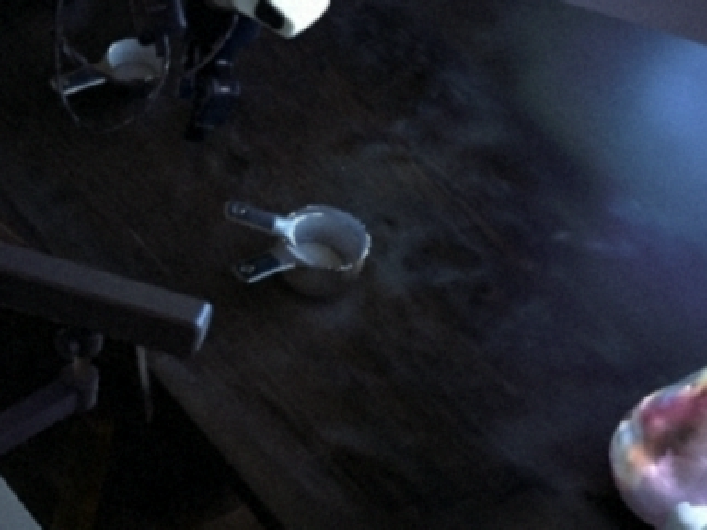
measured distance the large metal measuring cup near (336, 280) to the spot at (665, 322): 0.34 m
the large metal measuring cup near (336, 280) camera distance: 2.50 m
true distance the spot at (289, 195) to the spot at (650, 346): 0.39 m
